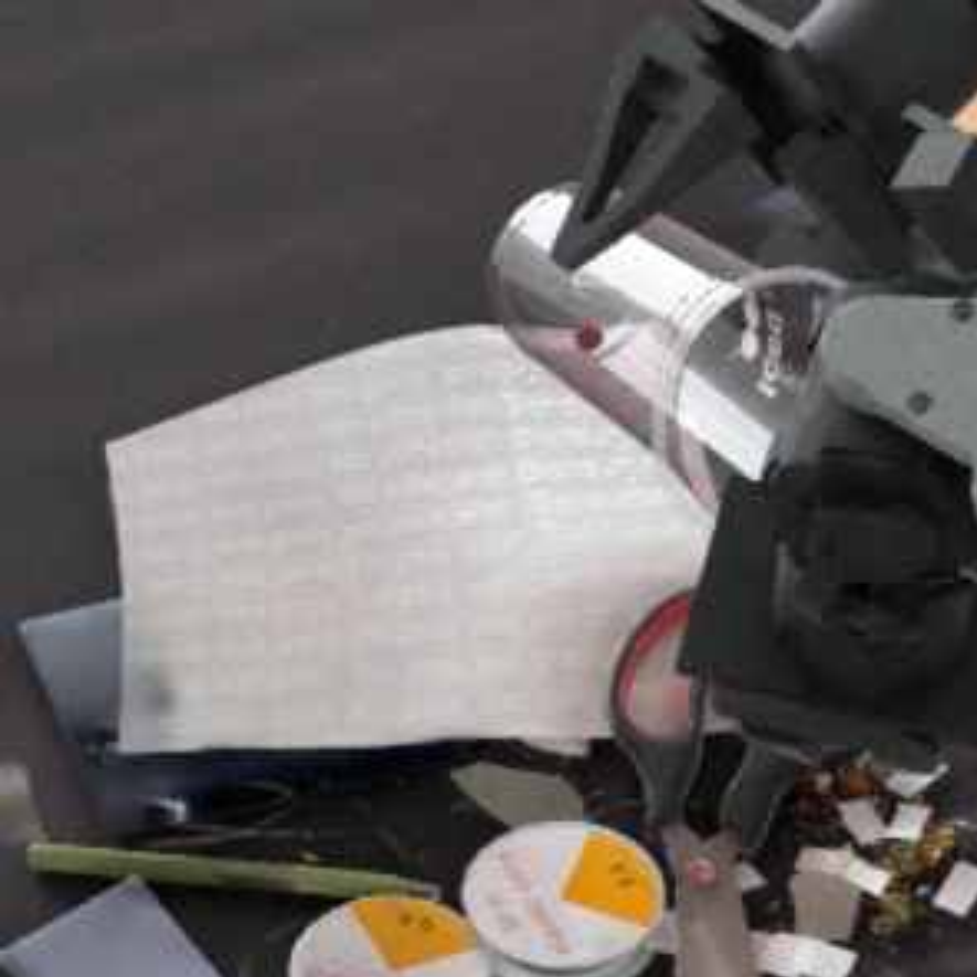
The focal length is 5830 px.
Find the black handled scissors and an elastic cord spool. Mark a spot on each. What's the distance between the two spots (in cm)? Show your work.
Black handled scissors: pixel (697, 869), depth ≈ 186.7 cm
Elastic cord spool: pixel (534, 928), depth ≈ 184.6 cm
Gap in the image plane ≈ 5.4 cm
Depth gap = 186.7 - 184.6 = 2.1 cm
Distance = √(gap in the image plane² + depth gap²) = √(5.4² + 2.1²) = 5.8 cm
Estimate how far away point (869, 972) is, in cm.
185.8
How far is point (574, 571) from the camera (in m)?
1.965
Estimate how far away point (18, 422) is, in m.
2.028
